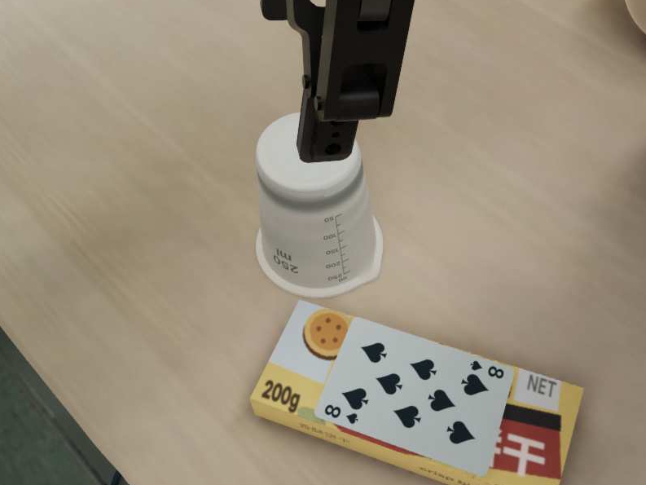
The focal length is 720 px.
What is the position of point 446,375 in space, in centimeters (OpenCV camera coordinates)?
(6.1, 6.6, 35.6)

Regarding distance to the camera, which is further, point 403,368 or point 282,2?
point 403,368

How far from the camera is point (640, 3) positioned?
477 mm

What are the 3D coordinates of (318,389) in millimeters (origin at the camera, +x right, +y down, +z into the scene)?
(-2, 73, 358)

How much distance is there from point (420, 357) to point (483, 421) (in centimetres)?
4.4

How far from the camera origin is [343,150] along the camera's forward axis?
28.2 centimetres

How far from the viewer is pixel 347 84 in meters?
0.242

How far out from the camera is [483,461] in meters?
0.332

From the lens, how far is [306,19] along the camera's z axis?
0.246 meters

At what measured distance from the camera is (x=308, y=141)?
0.284m

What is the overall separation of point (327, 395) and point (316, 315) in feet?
0.150

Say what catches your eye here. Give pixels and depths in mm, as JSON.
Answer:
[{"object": "white playing card", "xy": [446, 425], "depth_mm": 342}]

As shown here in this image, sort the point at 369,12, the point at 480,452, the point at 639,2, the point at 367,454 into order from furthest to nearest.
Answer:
the point at 639,2, the point at 367,454, the point at 480,452, the point at 369,12

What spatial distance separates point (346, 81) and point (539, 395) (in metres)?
0.194

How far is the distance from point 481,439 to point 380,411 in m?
0.049

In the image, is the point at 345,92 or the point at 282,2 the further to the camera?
the point at 282,2

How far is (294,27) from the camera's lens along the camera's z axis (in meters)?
0.252

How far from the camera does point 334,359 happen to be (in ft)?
1.202
